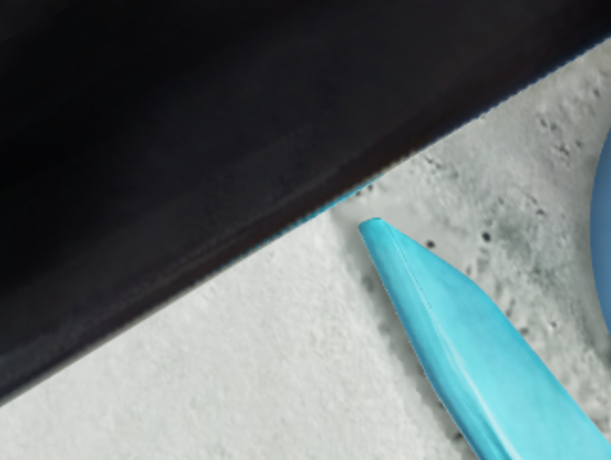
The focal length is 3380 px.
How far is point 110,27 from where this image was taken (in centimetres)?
49.3

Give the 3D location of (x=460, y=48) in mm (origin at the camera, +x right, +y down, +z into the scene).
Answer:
(24, -28, 513)

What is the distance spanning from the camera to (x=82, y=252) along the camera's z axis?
47.4cm

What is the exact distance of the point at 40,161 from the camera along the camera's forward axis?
47.6cm

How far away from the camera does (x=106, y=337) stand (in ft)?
1.564

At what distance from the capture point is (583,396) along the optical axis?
1.901 feet

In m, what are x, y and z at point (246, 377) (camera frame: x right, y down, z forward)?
(-0.009, 0.024, 0.546)

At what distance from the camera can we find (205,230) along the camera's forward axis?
485 millimetres

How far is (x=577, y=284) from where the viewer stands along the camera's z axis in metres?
0.583

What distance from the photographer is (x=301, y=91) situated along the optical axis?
497 mm

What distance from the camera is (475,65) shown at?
0.514 meters
